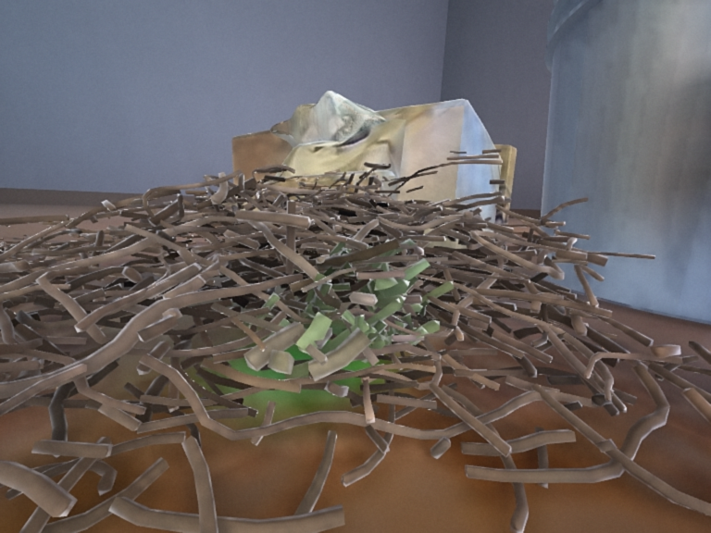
In camera coordinates, point x=505, y=192 has a depth of 719 mm.
Measured from the camera, point x=607, y=50 is 245 mm away.
From point x=607, y=50 to point x=92, y=330 it is 376 mm.
The depth of point x=247, y=313 is 110 mm.
Point x=92, y=330 lies at roughly 95 mm from the camera.
In camera coordinates, point x=52, y=470 has a depth of 73 mm.
Looking through the camera, point x=599, y=169 is about 257 mm away.
